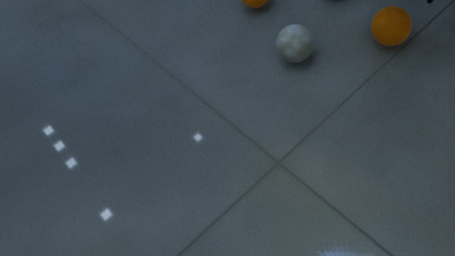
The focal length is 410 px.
Q: Give your best guess for how wide the white ball at [290, 49] is.
1) 2.7 in
2) 1.6 in
3) 0.9 in
A: 2) 1.6 in
Q: What width must the gripper clear to close on the orange ball at [396, 28]?
1) 2.4 in
2) 1.6 in
3) 1.0 in
A: 2) 1.6 in
